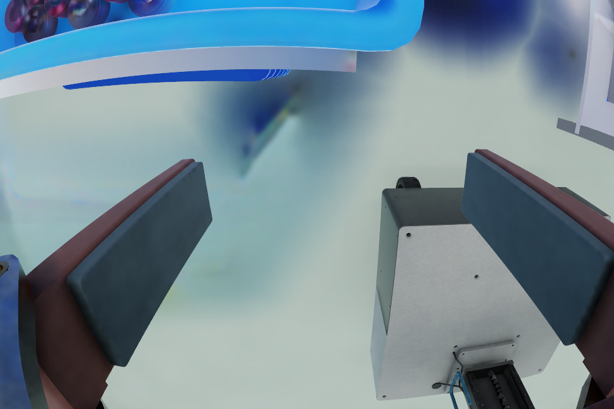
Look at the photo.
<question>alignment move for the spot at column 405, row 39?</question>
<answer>Right: 1.3 inches, up: 1.9 inches.</answer>
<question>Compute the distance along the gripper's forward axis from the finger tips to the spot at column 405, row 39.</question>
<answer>1.9 inches.</answer>
